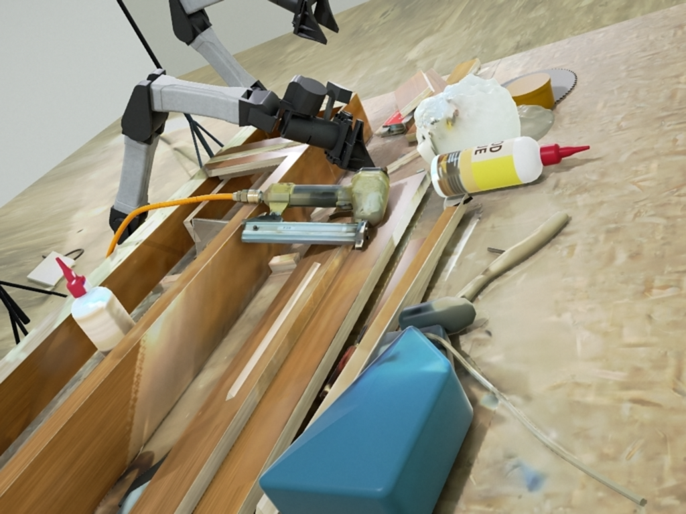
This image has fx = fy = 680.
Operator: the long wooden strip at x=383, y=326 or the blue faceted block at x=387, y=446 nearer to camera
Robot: That's the blue faceted block.
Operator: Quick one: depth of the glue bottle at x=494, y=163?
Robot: About 1.096m from the camera.
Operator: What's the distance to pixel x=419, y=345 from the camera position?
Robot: Depth: 0.752m.
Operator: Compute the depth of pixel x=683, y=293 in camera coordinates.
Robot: Approximately 0.761m.
